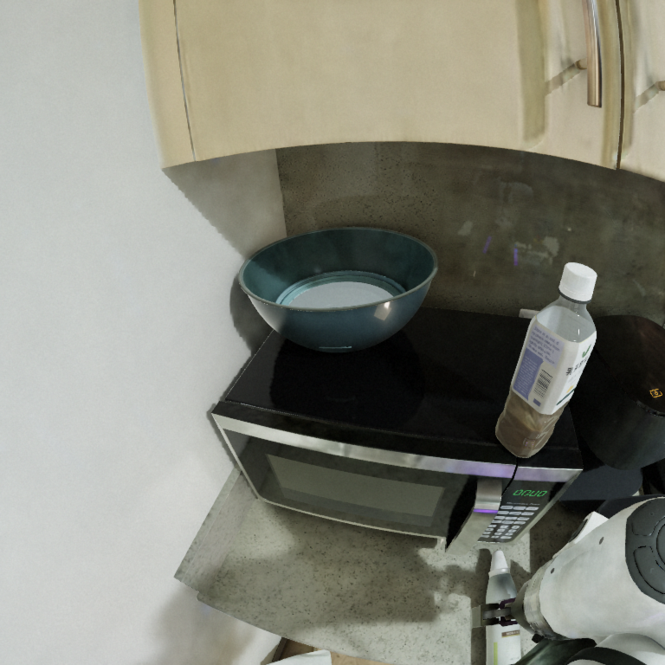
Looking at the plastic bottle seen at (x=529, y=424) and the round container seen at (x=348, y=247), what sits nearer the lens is the plastic bottle.
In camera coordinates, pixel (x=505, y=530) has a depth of 39.8 cm.
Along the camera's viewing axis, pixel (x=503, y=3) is 14.4 cm out.
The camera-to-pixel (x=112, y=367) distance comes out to 29.4 cm.
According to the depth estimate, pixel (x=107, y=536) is 27.2 cm from the camera.
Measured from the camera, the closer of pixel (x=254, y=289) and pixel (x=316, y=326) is pixel (x=316, y=326).
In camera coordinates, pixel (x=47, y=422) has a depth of 21.6 cm.
